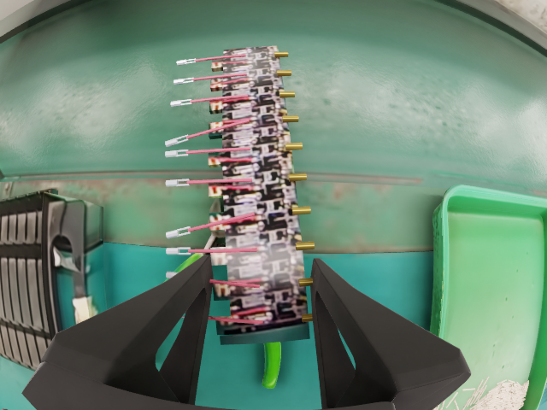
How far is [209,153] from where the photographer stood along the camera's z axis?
0.414 feet

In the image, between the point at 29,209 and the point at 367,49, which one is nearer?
the point at 29,209

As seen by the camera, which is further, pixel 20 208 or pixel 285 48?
pixel 285 48

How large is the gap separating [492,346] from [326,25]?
334 mm

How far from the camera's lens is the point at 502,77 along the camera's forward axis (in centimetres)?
22.7

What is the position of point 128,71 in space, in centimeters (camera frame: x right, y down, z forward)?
(-14.3, -13.2, 21.1)

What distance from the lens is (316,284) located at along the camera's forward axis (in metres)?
0.100

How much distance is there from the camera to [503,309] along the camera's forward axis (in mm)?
144

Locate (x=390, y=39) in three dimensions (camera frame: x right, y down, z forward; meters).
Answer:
(0.125, -0.177, 0.226)

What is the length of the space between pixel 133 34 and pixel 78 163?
0.523ft

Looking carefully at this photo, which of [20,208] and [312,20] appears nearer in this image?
[20,208]

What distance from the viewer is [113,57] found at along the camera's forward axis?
217 millimetres

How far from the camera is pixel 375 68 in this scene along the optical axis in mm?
214

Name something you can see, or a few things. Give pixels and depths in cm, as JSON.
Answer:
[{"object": "green handled cutting pliers", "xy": [270, 358], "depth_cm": 13.7}, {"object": "circuit board panel", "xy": [260, 137], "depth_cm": 12.9}]

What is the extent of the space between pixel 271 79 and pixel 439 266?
0.155 meters

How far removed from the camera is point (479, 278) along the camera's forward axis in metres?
0.150

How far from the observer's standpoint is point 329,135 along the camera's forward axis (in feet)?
0.641

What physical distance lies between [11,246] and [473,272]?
0.369 m
